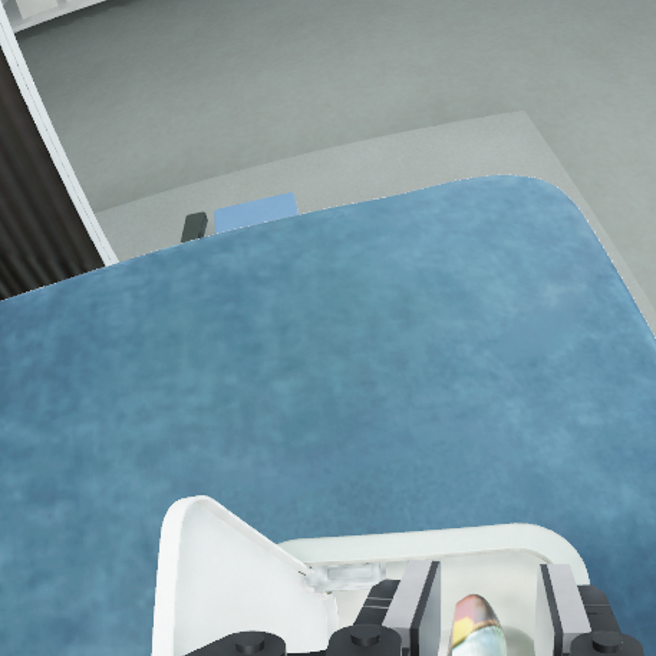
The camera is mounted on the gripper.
In camera coordinates, the point at (315, 226) has a depth of sixty-three centimetres.
Between the point at (358, 349) and the point at (46, 273), the object deeper in the scene is the point at (46, 273).
The camera sees the point at (335, 580) at a depth of twenty-seven centimetres.
